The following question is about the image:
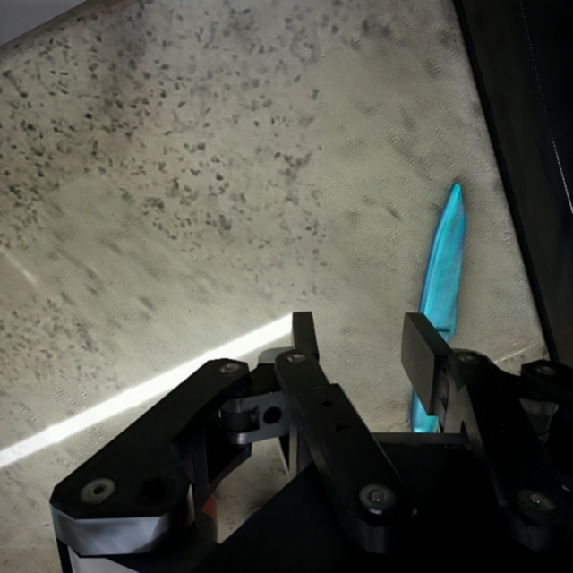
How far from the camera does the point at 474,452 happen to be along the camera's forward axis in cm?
8.8

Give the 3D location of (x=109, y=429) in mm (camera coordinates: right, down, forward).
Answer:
(-117, 94, 292)

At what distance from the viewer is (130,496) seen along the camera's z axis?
0.076m

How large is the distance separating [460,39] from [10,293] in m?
0.286

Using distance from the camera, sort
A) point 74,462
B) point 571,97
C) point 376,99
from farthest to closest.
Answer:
point 74,462 → point 376,99 → point 571,97

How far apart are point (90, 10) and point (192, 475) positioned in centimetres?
22.3

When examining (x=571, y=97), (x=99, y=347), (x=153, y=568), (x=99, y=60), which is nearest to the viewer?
(x=153, y=568)

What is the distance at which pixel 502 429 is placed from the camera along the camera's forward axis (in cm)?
8.9

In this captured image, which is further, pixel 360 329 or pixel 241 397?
pixel 360 329

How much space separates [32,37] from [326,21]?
0.146 metres

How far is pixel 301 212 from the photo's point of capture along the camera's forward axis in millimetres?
257

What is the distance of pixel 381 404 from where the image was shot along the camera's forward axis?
30.9cm

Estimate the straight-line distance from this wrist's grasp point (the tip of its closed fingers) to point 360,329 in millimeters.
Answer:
118

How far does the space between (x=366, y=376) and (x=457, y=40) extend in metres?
0.206

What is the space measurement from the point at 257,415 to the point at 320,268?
158 mm

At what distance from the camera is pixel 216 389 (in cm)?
10.9

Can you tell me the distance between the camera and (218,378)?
4.51 inches

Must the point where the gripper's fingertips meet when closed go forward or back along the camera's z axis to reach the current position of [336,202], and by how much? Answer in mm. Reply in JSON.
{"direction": "forward", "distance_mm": 85}

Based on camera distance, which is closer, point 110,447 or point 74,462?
point 110,447

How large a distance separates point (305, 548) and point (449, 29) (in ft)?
0.833

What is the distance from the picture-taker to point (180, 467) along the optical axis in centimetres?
8.3

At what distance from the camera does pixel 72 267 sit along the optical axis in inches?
9.98

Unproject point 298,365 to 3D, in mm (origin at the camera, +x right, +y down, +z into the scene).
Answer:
(3, 22, 120)

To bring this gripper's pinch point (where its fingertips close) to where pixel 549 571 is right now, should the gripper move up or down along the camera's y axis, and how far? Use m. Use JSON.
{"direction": "down", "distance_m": 0.024}

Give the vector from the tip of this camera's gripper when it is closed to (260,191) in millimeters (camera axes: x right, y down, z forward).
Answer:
(-42, -72, 78)

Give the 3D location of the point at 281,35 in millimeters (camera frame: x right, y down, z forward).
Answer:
(-3, -128, 225)

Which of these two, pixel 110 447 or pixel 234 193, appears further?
pixel 234 193
